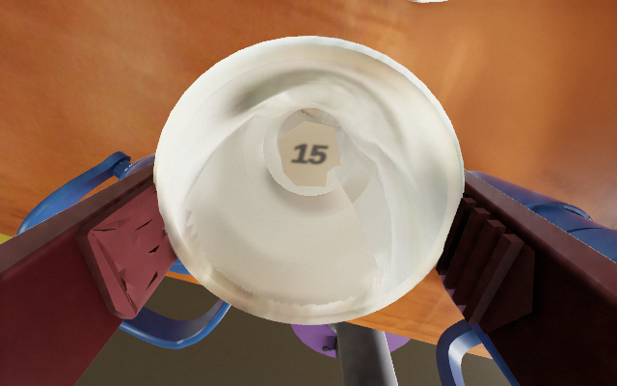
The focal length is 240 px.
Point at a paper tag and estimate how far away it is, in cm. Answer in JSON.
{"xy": [312, 151], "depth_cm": 11.2}
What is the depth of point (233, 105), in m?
0.063
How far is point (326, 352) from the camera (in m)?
1.053
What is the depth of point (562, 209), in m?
0.131
